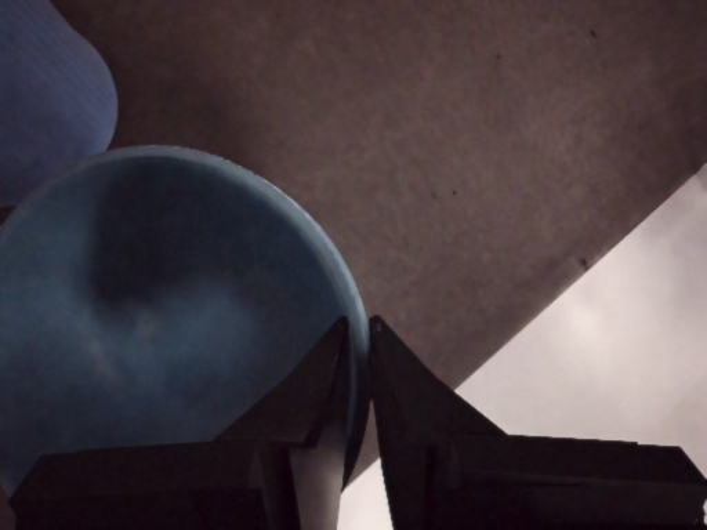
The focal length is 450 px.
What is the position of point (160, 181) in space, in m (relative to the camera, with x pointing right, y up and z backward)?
(-0.059, 0.026, -0.138)

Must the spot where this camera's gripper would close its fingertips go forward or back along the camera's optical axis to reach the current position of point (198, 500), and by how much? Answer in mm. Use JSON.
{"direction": "back", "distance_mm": 81}

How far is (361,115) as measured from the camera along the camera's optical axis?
10.42 inches

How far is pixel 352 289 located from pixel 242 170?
40mm

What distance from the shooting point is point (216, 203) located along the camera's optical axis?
5.91 inches

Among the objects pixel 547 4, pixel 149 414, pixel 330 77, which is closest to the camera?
pixel 149 414

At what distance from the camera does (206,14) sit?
245 millimetres

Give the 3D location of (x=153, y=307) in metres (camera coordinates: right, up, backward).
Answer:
(-0.077, -0.016, -0.174)

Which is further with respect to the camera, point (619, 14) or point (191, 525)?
point (619, 14)

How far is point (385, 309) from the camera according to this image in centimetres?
26.1

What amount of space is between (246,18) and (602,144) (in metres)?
0.245

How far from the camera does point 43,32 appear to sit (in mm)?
140

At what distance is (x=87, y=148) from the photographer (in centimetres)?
17.8

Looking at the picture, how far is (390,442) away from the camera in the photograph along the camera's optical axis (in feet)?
0.292

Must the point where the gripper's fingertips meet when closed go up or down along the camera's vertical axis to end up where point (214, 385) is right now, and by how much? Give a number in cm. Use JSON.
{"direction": "down", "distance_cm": 2.7}

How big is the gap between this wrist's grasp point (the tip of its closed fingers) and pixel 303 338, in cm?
4.1

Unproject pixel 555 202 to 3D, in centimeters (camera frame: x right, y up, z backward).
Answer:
(13.3, 4.1, -29.7)

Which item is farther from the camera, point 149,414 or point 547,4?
point 547,4

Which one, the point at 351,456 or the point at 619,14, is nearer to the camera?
the point at 351,456

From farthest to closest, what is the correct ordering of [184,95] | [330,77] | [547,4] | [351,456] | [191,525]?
[547,4], [330,77], [184,95], [351,456], [191,525]

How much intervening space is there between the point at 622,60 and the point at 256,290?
31.1 centimetres

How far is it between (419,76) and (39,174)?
0.682 feet

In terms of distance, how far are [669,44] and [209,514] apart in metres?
0.420

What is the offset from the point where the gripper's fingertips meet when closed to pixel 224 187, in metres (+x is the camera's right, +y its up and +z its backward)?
(-0.041, 0.044, -0.006)

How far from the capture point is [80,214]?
14.0cm

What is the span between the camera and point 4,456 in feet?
0.433

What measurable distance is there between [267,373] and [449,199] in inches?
6.34
